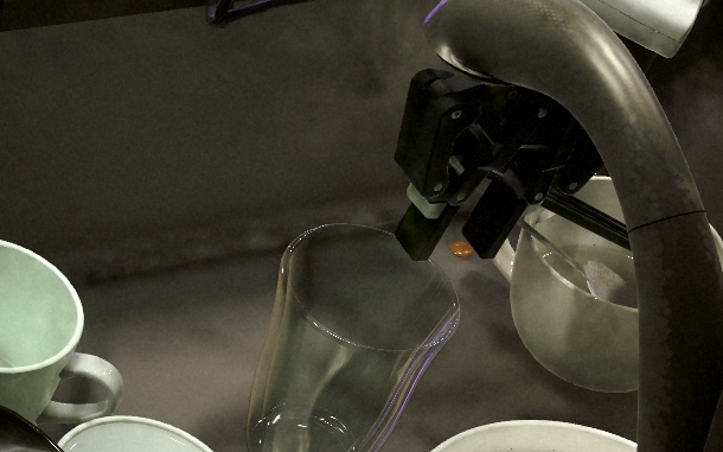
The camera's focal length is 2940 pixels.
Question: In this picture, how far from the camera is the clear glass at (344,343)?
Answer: 4.4 ft

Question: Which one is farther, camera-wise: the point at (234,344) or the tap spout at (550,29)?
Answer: The point at (234,344)

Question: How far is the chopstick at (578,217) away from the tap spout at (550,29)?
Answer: 1.4 ft

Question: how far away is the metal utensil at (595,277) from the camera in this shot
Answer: 5.1 ft

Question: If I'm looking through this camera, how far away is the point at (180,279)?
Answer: 5.0 ft

